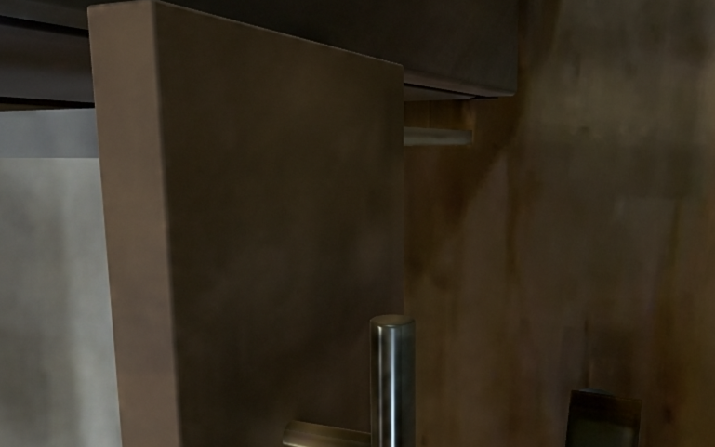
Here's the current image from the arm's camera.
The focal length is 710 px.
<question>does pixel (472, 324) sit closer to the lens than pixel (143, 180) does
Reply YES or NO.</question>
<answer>NO.</answer>
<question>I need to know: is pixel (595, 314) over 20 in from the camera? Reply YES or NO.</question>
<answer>YES.</answer>
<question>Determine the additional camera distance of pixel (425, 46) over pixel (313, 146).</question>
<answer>14.4 in.</answer>
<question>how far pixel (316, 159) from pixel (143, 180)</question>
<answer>2.6 in.</answer>
